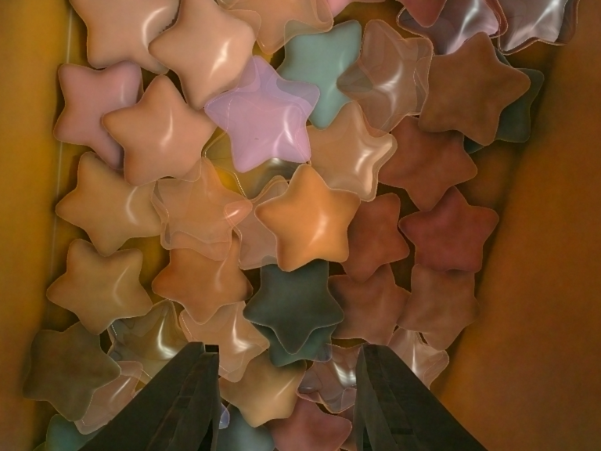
### the depth at the dark olive star near (78,366)?
4.3 inches

### Guess how far pixel (346,198) is from the lens.
4.1 inches

### Quick check: how far is pixel (404,200) from the violet star near (271,111)?
1.5 inches

